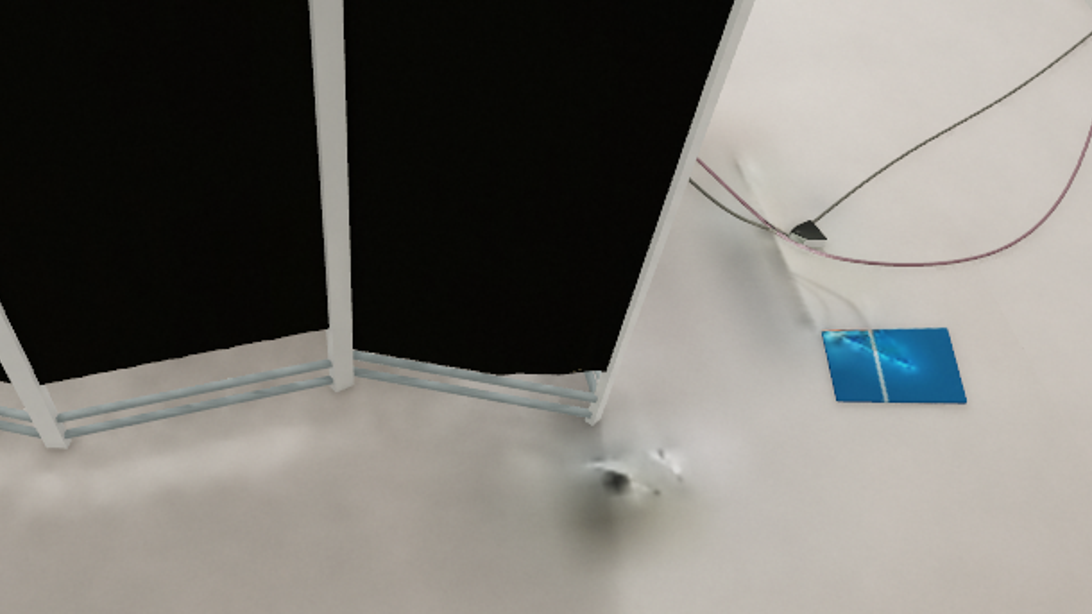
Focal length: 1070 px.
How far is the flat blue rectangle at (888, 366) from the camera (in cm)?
219.9
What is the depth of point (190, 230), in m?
1.567
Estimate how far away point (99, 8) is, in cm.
121.6
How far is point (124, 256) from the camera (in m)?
1.576
